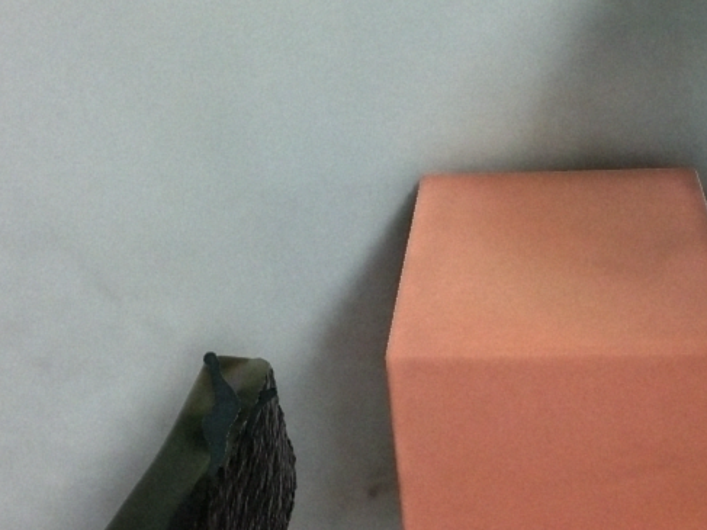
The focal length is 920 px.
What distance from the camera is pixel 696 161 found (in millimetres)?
108

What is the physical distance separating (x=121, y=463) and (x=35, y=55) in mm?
67

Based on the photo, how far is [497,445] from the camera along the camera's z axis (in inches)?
3.56

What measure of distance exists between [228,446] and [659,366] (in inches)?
1.60

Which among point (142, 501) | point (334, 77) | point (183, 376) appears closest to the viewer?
point (142, 501)

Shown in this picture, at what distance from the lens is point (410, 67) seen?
10.7 centimetres

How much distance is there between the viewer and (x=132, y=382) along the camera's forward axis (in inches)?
5.57

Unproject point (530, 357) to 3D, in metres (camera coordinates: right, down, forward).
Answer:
(0.016, 0.009, 0.084)

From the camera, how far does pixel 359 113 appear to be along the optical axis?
111 millimetres

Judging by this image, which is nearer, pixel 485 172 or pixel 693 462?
pixel 693 462

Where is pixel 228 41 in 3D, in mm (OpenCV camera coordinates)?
(-14, -26, 109)

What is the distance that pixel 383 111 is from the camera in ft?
0.363

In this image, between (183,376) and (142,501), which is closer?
(142,501)

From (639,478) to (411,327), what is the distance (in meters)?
0.028

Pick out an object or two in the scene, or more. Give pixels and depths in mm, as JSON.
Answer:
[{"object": "light red cube", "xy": [546, 436], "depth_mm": 89}]

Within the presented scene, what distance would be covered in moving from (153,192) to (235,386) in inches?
1.44

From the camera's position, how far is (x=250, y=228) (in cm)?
12.3

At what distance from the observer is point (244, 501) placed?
9.5cm
